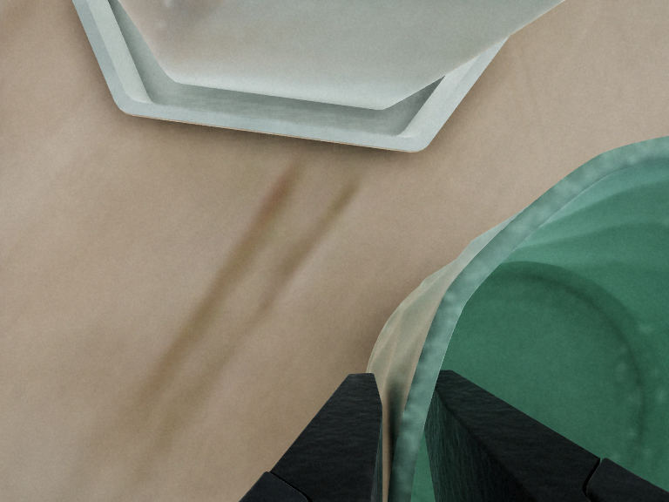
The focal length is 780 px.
40 centimetres: is the spot at <554, 394> farther than that from the camera? Return a boolean.

False

20 centimetres: is the spot at <412, 328> farther than that from the camera? Return a boolean.

False

21 centimetres: is the spot at <442, 30> farther than that from the camera? Return a boolean.

False

